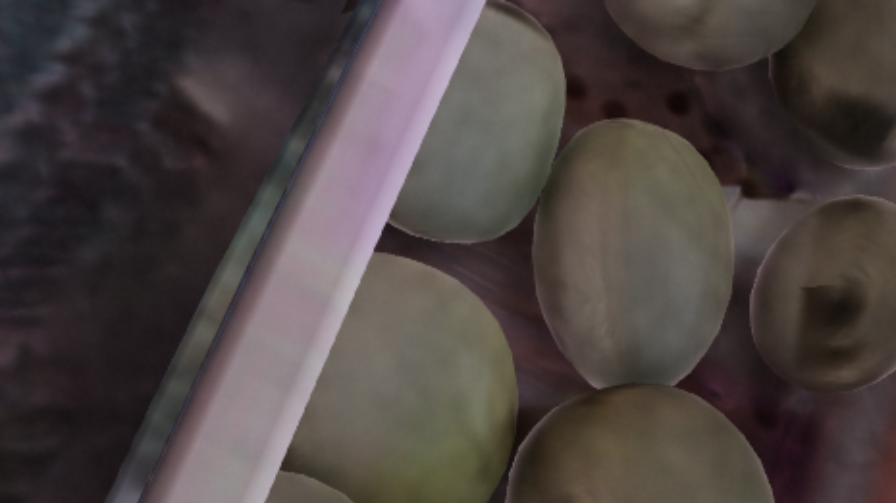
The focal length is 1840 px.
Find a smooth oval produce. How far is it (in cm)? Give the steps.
Location: (596, 263)
Opposite edges: (532, 257), (733, 246)
Span in the image = sqrt((733 - 532)^2 + (257 - 246)^2) = 201 px
Physical span: about 7.0 cm
Depth = focal length * physical span / span in the image = 1840 * 7.0 / 201 = 64.1 cm
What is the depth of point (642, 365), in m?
0.62
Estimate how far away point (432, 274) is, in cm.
58.1
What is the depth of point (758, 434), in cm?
68.2
